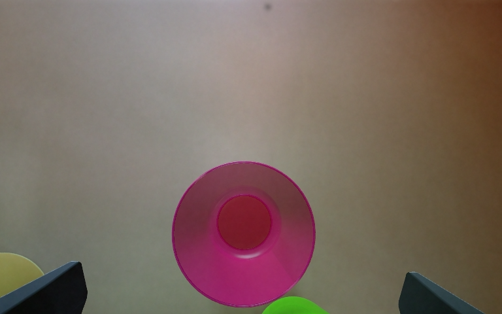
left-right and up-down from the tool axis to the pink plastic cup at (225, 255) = Left by 0.02 m, down by 0.10 m.
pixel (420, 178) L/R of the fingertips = Right.
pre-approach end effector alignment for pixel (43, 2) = Left by 0.17 m, up by 0.08 m.
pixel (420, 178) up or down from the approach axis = Down.
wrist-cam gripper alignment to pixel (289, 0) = Right by 0.03 m, up by 0.08 m.
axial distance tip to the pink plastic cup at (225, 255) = 0.12 m.
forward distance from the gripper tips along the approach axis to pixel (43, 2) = 0.23 m.
